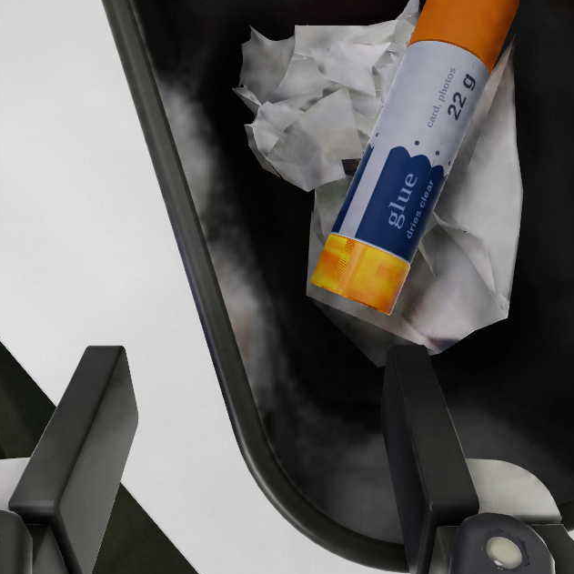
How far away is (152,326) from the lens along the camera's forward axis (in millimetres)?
273

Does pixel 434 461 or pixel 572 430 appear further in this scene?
pixel 572 430

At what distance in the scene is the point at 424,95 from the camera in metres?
0.155

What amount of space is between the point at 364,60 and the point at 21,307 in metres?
0.204

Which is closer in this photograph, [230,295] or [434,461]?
[434,461]

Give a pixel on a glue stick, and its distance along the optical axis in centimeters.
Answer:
(426, 91), 15.5 centimeters

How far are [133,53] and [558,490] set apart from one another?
0.122 meters

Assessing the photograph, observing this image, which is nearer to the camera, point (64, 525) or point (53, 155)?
point (64, 525)

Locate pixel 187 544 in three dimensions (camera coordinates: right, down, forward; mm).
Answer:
(-48, 124, 262)

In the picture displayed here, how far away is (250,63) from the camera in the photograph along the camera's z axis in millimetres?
205

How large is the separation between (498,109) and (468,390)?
0.106 metres

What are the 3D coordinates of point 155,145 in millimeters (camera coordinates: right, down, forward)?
(-26, -28, 109)

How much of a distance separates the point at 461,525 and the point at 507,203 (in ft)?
0.432

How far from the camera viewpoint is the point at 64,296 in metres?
0.275

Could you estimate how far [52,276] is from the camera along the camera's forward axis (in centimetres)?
27.6

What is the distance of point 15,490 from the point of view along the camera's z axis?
7.6 cm

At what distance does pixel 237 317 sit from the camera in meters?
0.118

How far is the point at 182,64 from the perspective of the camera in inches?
7.57
